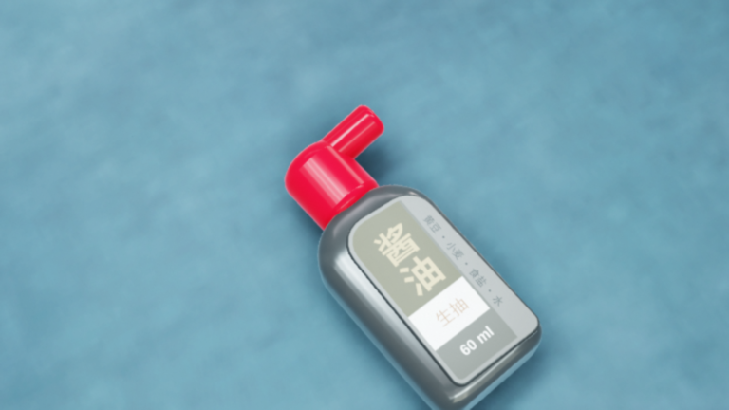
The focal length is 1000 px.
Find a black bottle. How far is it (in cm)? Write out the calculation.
Pixel: (454, 321)
Opposite edges: (345, 208), (502, 382)
Size in pixels = √((502 − 345)² + (382 − 208)²) = 234 px
Physical size ≈ 8.1 cm
Distance = focal length × physical size / size in pixels = 1000 × 8.1 / 234 = 34.6 cm
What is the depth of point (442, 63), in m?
0.410
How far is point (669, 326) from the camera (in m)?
0.366
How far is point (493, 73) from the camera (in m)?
0.407
